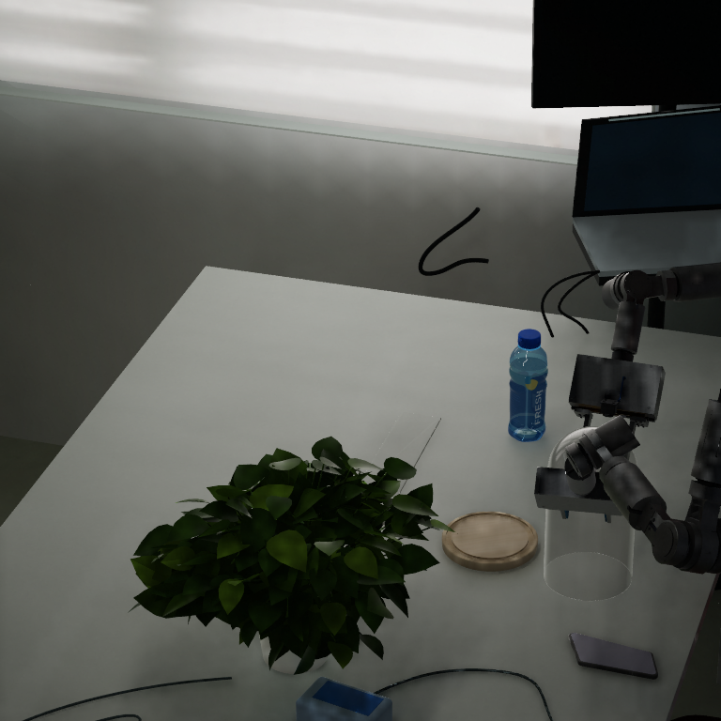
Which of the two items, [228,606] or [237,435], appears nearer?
[228,606]

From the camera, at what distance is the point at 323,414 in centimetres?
487.2

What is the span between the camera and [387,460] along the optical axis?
4160 millimetres

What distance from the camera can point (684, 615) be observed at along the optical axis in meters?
4.298

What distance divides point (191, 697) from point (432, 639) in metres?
0.410

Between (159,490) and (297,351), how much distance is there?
0.554m

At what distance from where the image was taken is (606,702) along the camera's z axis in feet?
13.429

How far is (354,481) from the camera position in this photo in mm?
4114

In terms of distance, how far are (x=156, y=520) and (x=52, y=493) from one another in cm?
21.1

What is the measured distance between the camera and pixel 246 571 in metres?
4.033

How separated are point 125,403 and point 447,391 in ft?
1.984

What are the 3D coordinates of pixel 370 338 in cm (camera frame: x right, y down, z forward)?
(1.9, -4.3, 512.6)

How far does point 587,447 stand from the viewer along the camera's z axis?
387.4 centimetres

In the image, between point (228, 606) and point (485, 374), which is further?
point (485, 374)

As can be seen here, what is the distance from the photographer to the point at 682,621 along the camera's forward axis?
14.049 feet

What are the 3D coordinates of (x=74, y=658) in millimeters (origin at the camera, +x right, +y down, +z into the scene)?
(-458, 477, 4205)

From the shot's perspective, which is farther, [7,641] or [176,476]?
[176,476]
